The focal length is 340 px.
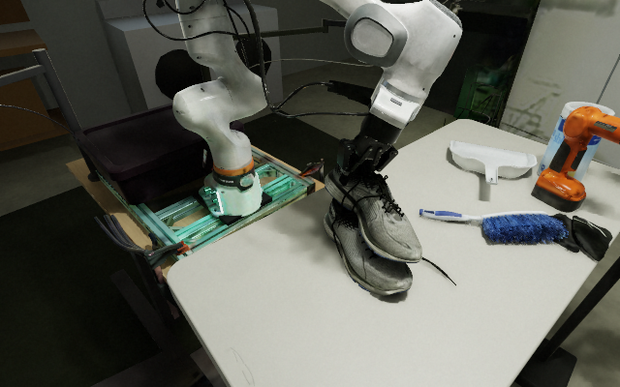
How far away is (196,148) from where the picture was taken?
1.12m

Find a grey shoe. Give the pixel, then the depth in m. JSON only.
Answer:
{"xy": [379, 211], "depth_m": 0.666}

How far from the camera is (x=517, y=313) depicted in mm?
651

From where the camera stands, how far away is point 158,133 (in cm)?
119.4

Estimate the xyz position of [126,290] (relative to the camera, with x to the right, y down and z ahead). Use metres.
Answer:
(-0.885, 0.469, 1.653)

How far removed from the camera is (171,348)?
141.4cm

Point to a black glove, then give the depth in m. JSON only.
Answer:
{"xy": [586, 229], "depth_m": 0.788}

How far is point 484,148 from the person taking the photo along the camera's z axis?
44.93 inches

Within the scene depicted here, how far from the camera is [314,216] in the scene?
2.930 ft

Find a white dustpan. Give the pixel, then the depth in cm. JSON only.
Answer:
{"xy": [511, 160], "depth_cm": 108.8}

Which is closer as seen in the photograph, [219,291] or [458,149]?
[219,291]

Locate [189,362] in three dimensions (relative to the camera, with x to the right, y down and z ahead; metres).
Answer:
(-0.483, 0.677, 1.373)

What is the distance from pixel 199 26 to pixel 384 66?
44.4 cm

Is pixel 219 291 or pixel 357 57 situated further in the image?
pixel 219 291

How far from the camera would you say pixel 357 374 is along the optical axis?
1.858 feet

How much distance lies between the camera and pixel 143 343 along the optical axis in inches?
60.51

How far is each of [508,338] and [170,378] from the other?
1.22 meters

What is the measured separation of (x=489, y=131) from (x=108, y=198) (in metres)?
1.38

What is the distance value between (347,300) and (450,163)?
62.6cm

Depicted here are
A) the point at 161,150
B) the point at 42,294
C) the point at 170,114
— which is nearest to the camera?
the point at 161,150
